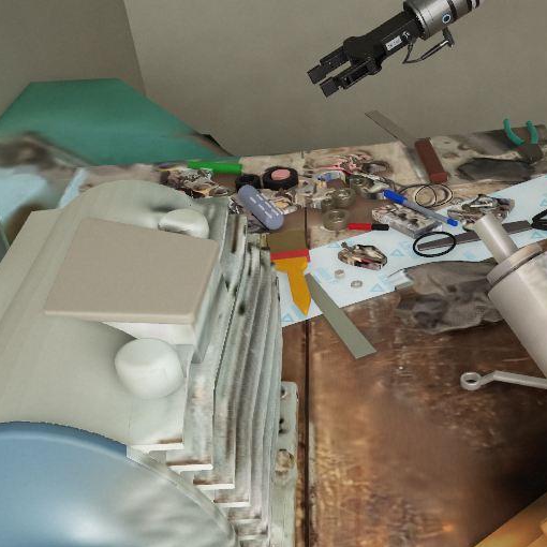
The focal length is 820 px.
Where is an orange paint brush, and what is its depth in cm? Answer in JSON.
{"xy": [290, 249], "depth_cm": 104.0}
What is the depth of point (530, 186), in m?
1.128
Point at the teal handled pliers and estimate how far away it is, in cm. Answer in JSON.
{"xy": [529, 148], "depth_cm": 121.0}
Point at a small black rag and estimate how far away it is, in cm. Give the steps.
Pixel: (505, 172)
Endpoints: (456, 169), (533, 169)
Size in the image = 533 − 456 = 77 px
Actual size ≈ 11.0 cm
Depth = focal length × actual size / size in the image = 820 × 11.0 / 77 = 117.1 cm
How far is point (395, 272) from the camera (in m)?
0.946
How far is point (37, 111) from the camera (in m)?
1.867
